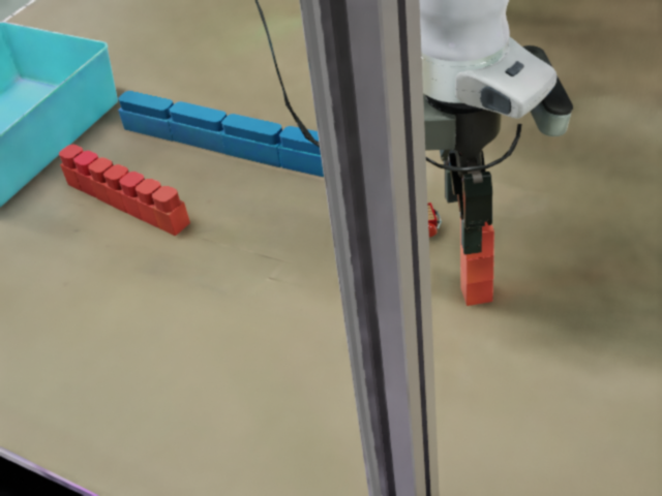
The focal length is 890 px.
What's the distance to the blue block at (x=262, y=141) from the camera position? Around 4 feet
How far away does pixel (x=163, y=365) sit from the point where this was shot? Around 3 feet
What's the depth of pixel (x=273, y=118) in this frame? Around 5 feet
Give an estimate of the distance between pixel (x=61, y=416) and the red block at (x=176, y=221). Around 1 foot
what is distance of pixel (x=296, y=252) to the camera Around 4 feet
